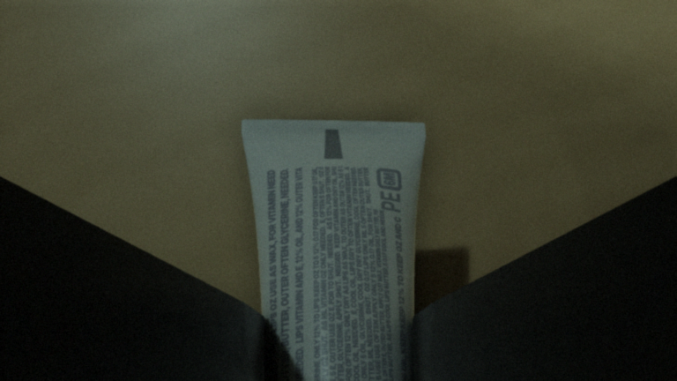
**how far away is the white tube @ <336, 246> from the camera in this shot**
8.2 centimetres

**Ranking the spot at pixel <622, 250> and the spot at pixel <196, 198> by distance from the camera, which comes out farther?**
The spot at pixel <196, 198>

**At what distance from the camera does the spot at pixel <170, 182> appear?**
12.5 centimetres

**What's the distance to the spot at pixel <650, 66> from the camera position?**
12.3 centimetres

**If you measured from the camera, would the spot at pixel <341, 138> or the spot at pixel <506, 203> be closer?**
The spot at pixel <341, 138>

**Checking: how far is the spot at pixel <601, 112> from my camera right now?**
12.2 centimetres

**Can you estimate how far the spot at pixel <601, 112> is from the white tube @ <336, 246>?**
6.4 centimetres

